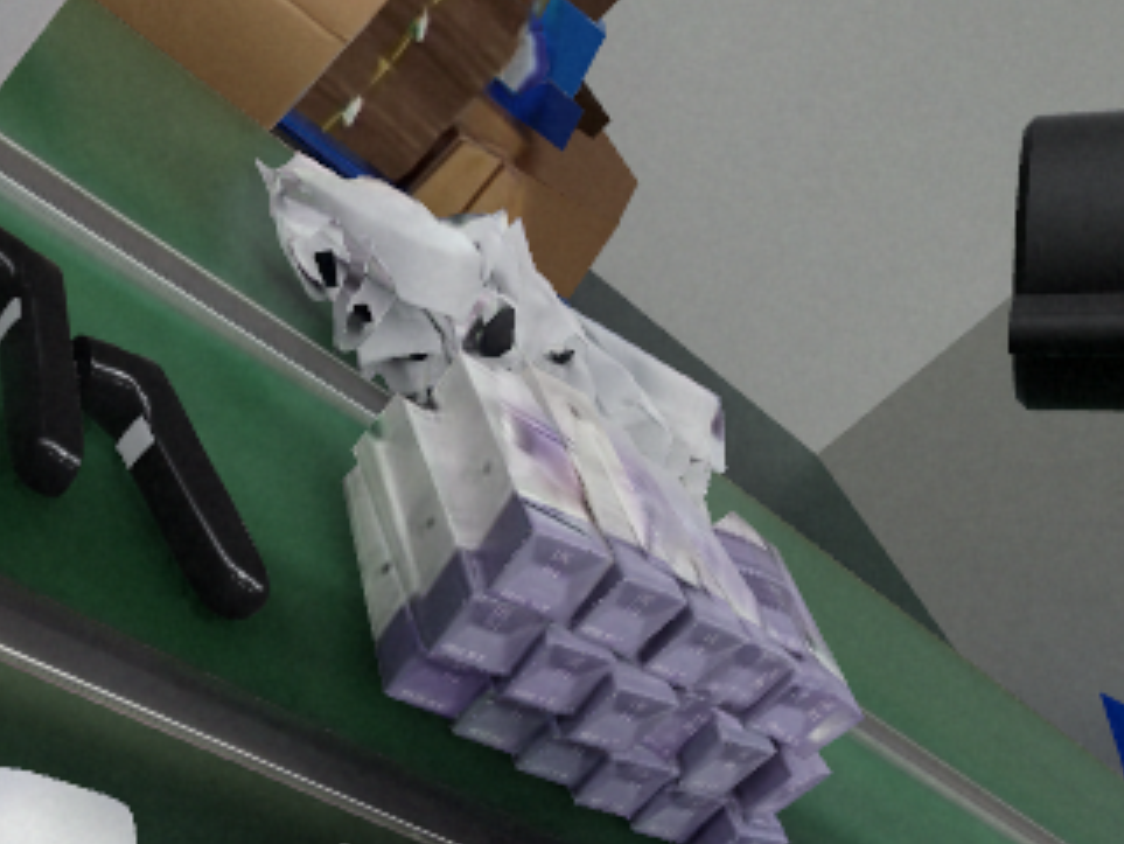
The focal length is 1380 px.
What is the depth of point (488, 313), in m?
1.05
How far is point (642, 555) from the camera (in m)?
0.69
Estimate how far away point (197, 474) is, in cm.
64.0
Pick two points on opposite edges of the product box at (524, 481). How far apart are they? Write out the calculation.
Actual size ≈ 6.3 cm
Opposite edges: (459, 512), (567, 462)
Size in pixels = √((567 − 459)² + (512 − 462)²) = 119 px
